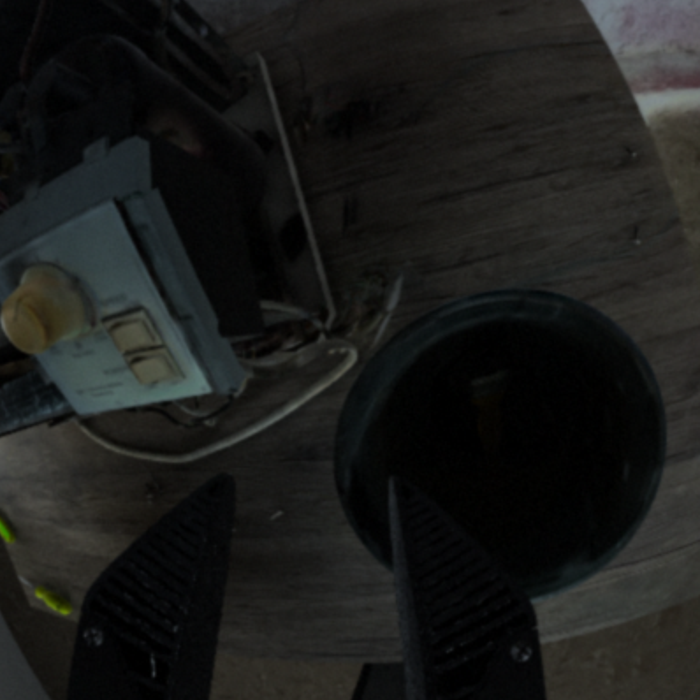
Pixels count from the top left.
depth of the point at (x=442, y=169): 0.367 meters
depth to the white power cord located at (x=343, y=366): 0.382 meters
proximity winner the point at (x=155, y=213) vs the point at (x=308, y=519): the point at (x=155, y=213)
